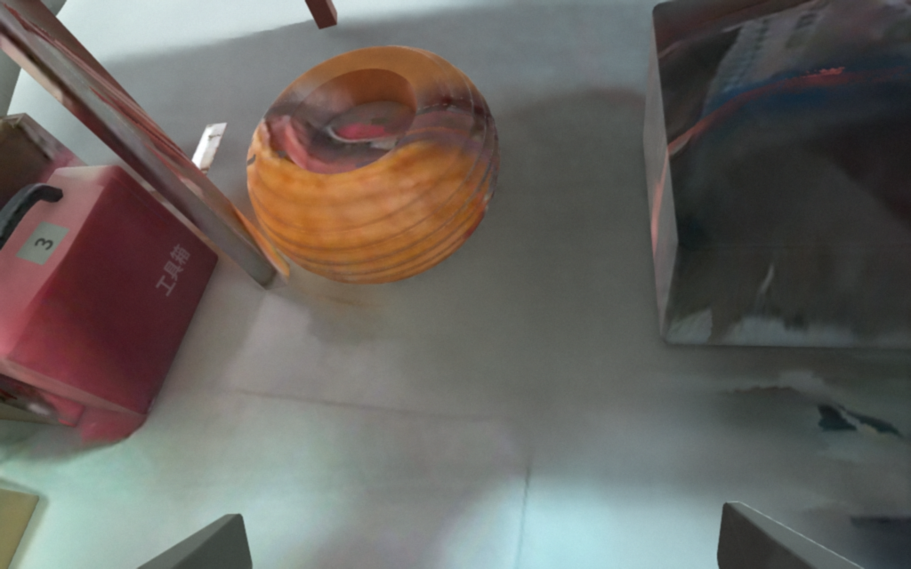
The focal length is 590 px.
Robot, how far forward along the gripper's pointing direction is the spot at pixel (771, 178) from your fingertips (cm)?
36.0 cm.

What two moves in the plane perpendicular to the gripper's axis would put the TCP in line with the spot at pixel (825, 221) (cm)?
Right: 26.6 cm, then down: 2.0 cm.

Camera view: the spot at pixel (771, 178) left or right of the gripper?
Right.

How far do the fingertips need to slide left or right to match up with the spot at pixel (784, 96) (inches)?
Right: 9.1 in.

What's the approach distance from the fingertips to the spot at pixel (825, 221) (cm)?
35.2 cm.

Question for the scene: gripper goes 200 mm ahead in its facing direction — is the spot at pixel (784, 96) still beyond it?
Yes.

